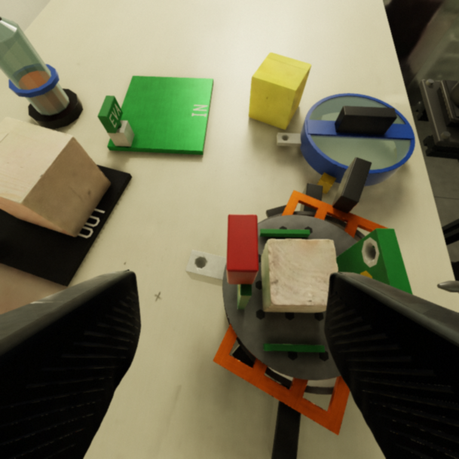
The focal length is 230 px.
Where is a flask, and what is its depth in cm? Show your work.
Location: (25, 82)
Edge pixels: (11, 90), (44, 62)
Apparent size = √((44 − 11)² + (90 − 62)²) = 43 px
Real size ≈ 5.6 cm
Depth = focal length × real size ÷ apparent size = 230 × 5.6 ÷ 43 = 30.0 cm
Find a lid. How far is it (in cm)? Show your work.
Location: (355, 123)
Edge pixels: (314, 104), (387, 179)
Apparent size = √((387 − 314)² + (179 − 104)²) = 105 px
Real size ≈ 13.2 cm
Depth = focal length × real size ÷ apparent size = 230 × 13.2 ÷ 105 = 28.9 cm
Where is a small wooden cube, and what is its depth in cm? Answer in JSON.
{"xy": [304, 260], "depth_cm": 13.6}
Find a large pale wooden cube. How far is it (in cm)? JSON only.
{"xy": [61, 170], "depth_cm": 22.5}
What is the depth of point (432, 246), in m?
0.268
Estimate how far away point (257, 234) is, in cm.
9.1
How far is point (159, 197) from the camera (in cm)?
29.8
